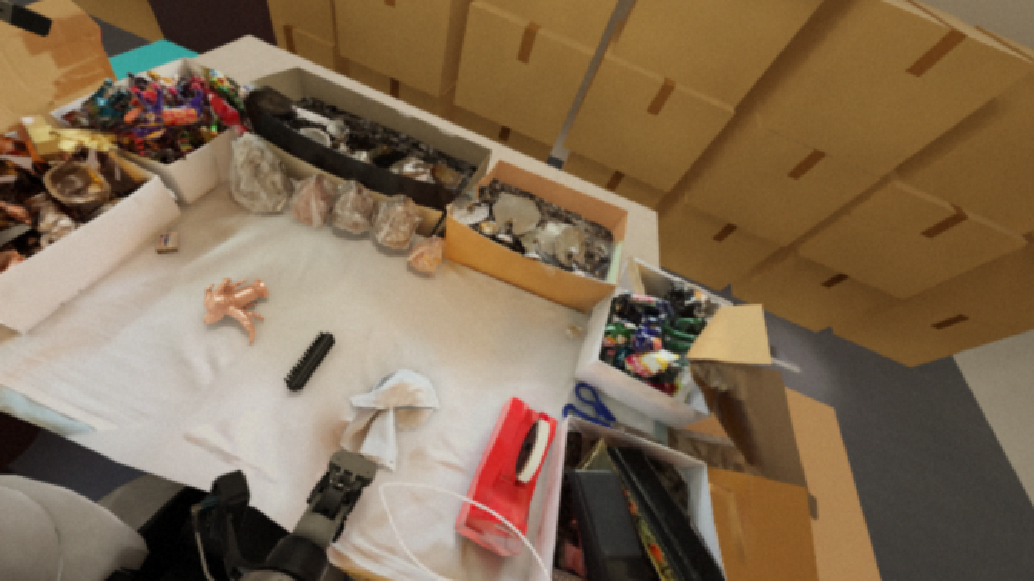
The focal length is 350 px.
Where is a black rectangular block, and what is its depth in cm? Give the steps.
Pixel: (609, 521)
Edges: (580, 552), (637, 542)
Apparent size = sqrt((637 - 580)^2 + (552 - 542)^2) = 58 px
Real size: about 7.6 cm
Distance = focal length * real size / apparent size = 350 * 7.6 / 58 = 45.9 cm
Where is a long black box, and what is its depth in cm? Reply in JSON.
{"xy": [659, 511], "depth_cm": 47.5}
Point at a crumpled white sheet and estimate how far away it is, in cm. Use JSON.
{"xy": [369, 432], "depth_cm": 52.9}
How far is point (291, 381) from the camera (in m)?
0.54
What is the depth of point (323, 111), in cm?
84.2
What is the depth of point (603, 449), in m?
0.53
